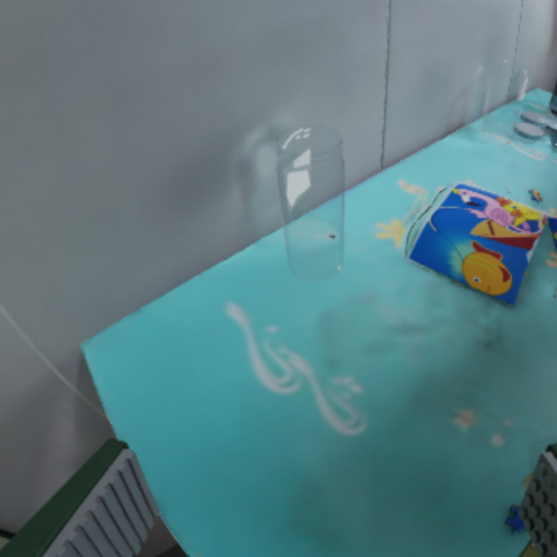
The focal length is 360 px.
I'd like the distance from the camera to the clear plastic tube at (310, 223). Answer in cm. Just the number. -> 24.7
Please compare the spot at (100, 489) and the curled picture card at (480, 255) and say which is nearer to the camera. -> spot at (100, 489)
Of the spot at (418, 178) and the spot at (494, 370), which one is farther from the camera? -> spot at (418, 178)
